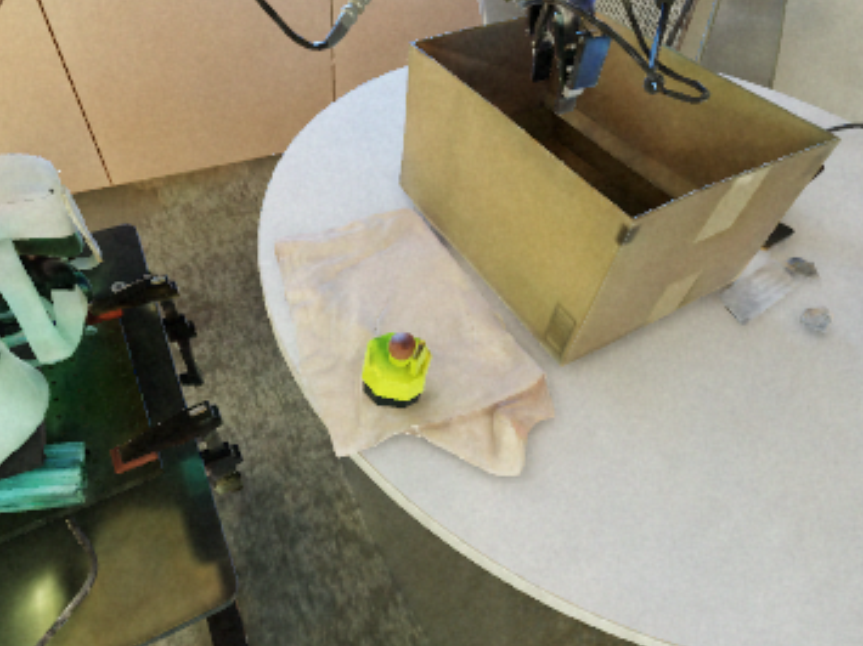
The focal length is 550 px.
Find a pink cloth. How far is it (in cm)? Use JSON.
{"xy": [346, 295], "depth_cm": 82.0}
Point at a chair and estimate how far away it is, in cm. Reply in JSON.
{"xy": [730, 52], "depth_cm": 152.9}
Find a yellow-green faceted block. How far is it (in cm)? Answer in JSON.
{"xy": [392, 372], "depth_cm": 65.5}
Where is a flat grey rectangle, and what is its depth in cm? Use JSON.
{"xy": [781, 282], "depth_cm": 89.2}
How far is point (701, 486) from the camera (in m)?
0.656
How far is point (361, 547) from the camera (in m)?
1.275
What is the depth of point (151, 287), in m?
0.733
